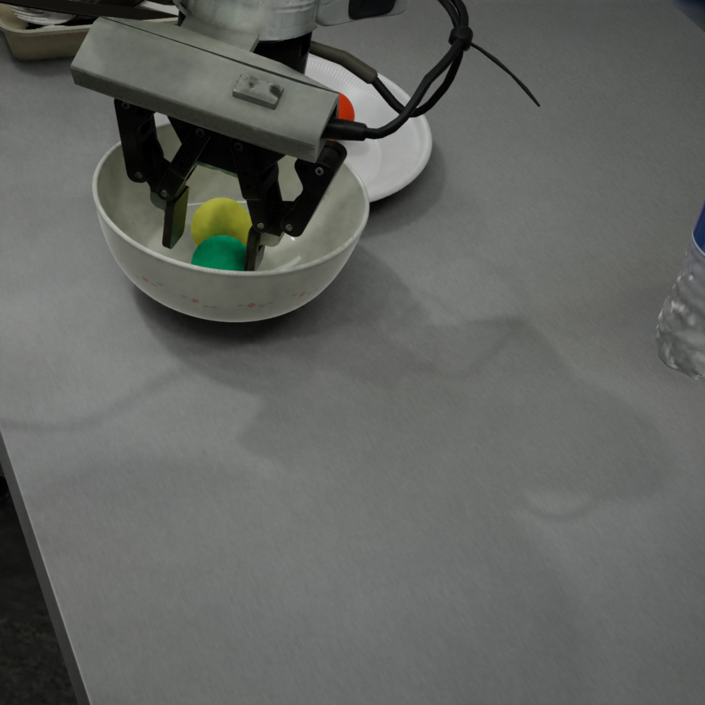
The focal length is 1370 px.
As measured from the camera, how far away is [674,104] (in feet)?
3.924

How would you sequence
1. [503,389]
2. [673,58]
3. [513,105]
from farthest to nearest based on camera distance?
[673,58] → [513,105] → [503,389]

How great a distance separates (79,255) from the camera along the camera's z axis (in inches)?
36.03

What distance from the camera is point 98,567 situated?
0.723 m

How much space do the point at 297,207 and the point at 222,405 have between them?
12.8cm

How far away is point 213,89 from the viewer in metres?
0.690

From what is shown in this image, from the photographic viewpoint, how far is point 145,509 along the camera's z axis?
0.758m

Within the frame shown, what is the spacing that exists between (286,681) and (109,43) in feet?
1.102

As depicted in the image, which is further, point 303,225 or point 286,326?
point 286,326

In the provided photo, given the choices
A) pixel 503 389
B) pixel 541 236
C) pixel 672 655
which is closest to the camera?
pixel 672 655

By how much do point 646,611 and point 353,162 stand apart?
439 mm

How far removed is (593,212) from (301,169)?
329mm

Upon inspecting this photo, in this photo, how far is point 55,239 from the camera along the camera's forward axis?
92.4 centimetres

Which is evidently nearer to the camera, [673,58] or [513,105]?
[513,105]

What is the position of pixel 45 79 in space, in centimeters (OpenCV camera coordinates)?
(-24.1, -21.4, 107.3)

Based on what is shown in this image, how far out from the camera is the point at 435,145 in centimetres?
108.7

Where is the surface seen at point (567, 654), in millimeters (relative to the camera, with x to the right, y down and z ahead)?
(114, 160, 726)

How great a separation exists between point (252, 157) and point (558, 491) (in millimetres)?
269

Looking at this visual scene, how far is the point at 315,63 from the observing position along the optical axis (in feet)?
3.651

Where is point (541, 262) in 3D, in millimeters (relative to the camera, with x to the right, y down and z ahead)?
(137, -65, 989)

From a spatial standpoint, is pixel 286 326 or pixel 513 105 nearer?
pixel 286 326

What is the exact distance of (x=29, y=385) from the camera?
0.816m

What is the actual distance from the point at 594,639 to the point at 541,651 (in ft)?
0.107
